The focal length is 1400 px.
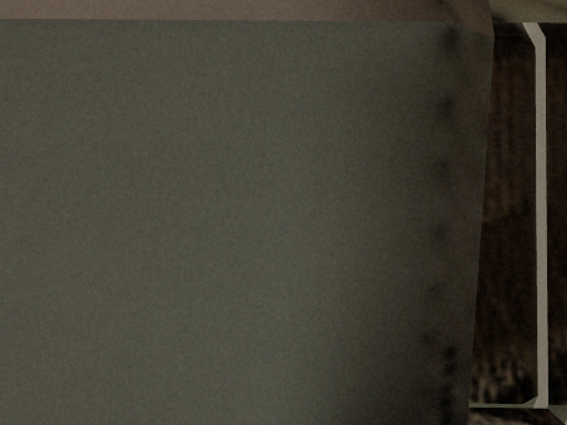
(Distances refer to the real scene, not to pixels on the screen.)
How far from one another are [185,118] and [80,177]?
13 mm

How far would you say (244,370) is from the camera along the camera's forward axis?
0.15 m

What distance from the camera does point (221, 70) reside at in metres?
0.14

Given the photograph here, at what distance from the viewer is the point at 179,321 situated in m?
0.15

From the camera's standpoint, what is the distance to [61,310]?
14.8cm

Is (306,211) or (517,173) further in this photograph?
(517,173)

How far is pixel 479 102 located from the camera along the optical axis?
0.14 m

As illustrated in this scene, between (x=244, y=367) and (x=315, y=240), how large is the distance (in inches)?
0.65

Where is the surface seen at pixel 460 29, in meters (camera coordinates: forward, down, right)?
(0.140, -0.018, 0.018)

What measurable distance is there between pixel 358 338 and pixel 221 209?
0.068 feet

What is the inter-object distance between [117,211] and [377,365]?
0.03m

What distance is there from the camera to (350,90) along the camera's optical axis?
14.0 cm

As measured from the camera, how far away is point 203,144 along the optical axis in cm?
14.2

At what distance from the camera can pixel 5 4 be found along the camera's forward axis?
13.8cm

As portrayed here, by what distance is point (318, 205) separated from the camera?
0.14 meters

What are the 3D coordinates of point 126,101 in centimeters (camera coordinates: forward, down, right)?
(14.0, -1.1, -1.6)

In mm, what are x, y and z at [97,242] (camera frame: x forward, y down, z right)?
(146, 3, -19)

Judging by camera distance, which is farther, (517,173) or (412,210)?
(517,173)

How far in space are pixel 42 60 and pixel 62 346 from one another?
0.03 m
